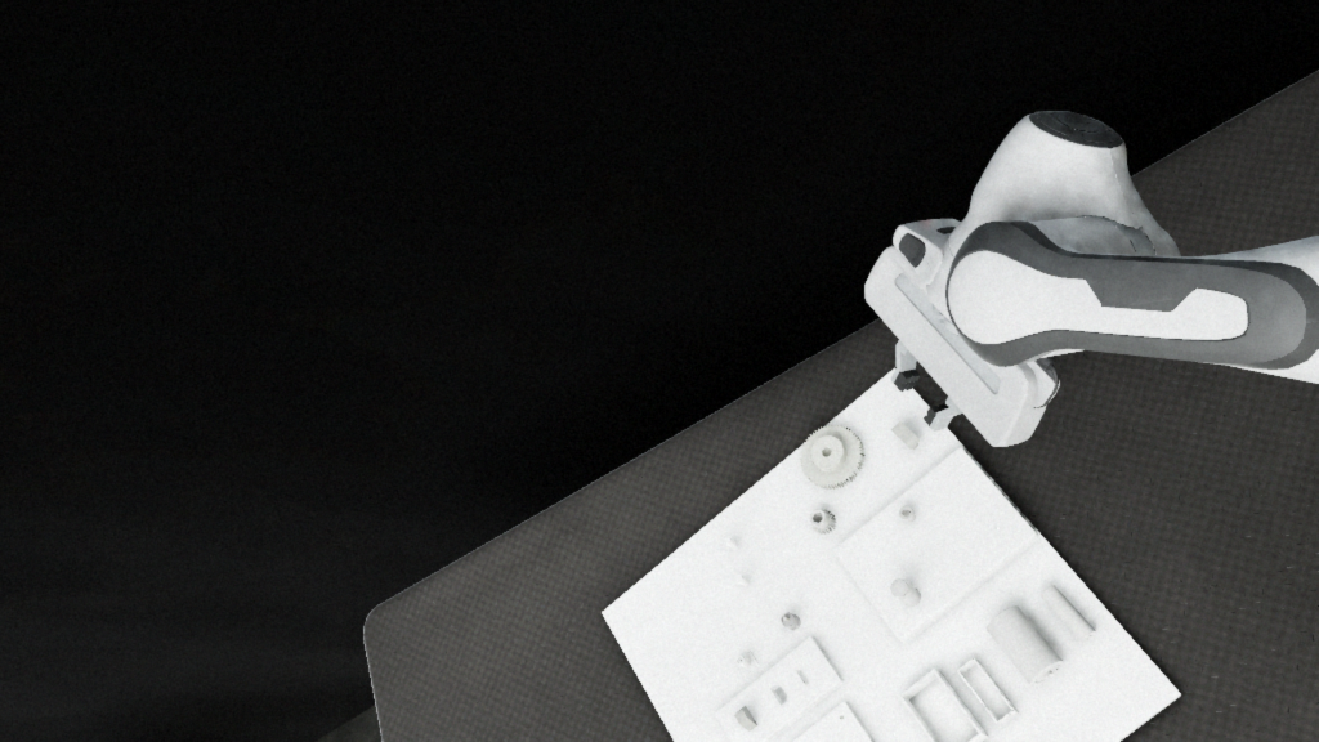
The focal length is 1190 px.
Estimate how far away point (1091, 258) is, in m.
0.748
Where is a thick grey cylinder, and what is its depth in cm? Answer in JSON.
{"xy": [1014, 622], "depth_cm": 98.1}
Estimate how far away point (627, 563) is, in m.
1.219
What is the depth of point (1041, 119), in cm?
86.8
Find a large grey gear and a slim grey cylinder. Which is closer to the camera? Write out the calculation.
Large grey gear: at (823, 456), depth: about 113.0 cm
Slim grey cylinder: at (1077, 626), depth: about 97.4 cm
Compare the depths: 97.4 < 113.0
Answer: slim grey cylinder
